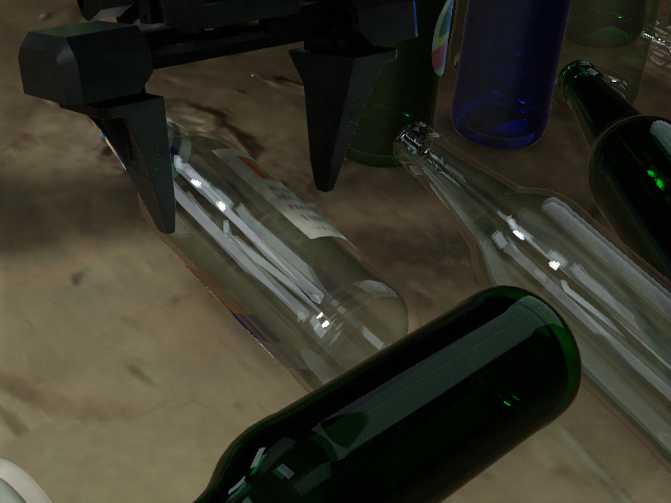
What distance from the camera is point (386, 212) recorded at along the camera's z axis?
684mm

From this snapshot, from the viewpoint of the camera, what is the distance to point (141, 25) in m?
0.61

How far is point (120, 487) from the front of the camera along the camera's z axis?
1.626 ft

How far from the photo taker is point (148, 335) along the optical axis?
578 mm

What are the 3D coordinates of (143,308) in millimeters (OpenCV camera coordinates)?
(-96, 28, 595)

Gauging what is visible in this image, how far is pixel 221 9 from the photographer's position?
1.731ft

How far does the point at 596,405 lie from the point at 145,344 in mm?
215

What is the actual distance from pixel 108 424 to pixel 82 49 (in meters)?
0.16

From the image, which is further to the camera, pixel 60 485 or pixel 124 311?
pixel 124 311

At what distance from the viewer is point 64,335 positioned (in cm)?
57.3

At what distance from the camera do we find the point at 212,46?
541 mm

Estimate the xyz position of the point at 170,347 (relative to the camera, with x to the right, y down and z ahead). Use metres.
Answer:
(-0.079, 0.046, 0.572)

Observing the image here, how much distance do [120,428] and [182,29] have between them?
0.18m

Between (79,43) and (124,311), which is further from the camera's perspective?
(124,311)

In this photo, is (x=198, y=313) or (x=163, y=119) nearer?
(x=163, y=119)

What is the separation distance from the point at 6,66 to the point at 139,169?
296mm

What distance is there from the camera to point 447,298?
24.45 inches
